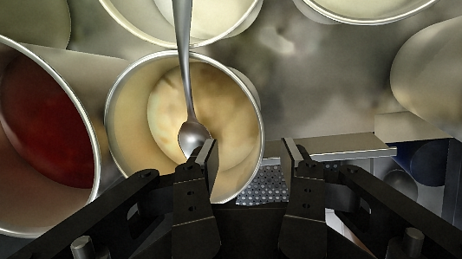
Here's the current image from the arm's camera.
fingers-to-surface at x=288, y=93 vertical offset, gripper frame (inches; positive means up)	0.8
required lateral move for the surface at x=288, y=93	right
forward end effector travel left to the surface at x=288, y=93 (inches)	5.1
